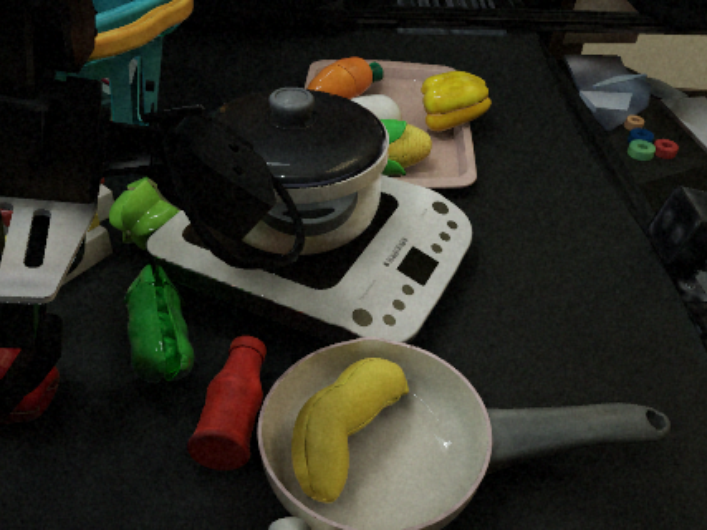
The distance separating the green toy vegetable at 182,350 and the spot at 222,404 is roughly 4.8 cm.
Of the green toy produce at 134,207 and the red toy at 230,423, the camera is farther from the green toy produce.
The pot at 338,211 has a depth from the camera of 40.3 cm.
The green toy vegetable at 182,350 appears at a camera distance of 39.8 cm.
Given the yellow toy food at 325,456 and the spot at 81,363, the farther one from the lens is the spot at 81,363.
